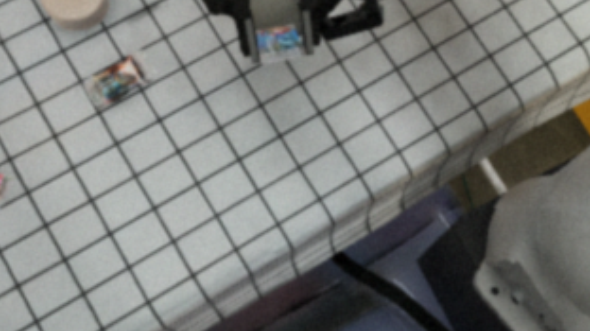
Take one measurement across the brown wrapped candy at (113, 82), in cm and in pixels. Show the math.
Physical size ≈ 6.5 cm
Endpoints: (89, 96), (147, 64)
Size in the image = √((147 - 89)² + (96 - 64)²) = 66 px
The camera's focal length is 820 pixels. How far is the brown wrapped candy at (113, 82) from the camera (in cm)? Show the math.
Depth = focal length · physical size / size in the image = 820 · 6.5 / 66 = 80.8 cm
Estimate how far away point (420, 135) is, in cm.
84.0
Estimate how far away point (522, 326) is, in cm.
78.6
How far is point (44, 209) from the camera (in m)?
0.786
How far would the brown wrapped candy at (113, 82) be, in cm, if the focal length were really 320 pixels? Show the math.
Depth = focal length · physical size / size in the image = 320 · 6.5 / 66 = 31.5 cm
